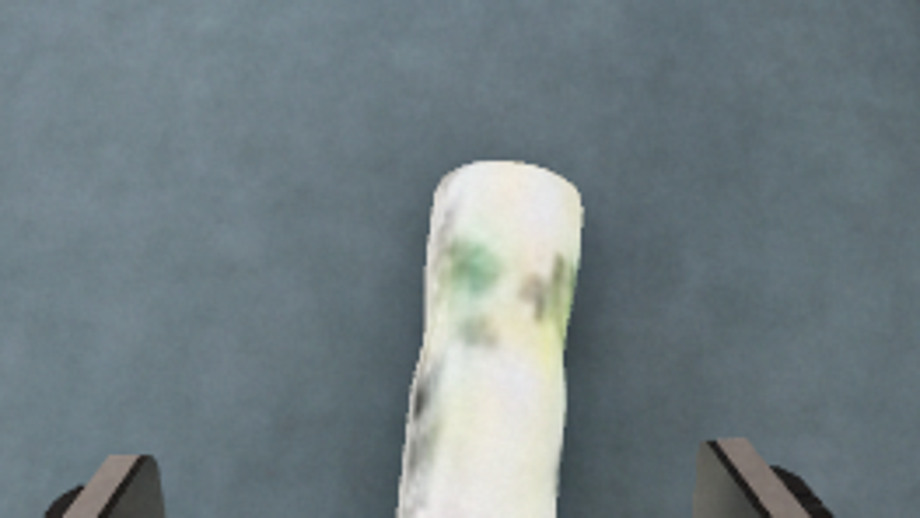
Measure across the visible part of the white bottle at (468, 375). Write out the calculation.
Physical span ≈ 3.5 cm
Edges: (416, 371), (563, 385)
Apparent span = √((563 − 416)² + (385 − 371)²) = 148 px
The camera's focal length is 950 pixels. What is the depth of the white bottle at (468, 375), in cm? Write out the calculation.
Distance from the camera = focal length × physical span ÷ apparent span = 950 × 3.5 ÷ 148 = 22.5 cm
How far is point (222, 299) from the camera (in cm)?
25.4
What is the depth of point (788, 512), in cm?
11.9
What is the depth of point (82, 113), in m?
0.261
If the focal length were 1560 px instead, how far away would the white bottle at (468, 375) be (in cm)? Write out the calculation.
Distance from the camera = focal length × physical span ÷ apparent span = 1560 × 3.5 ÷ 148 = 36.9 cm
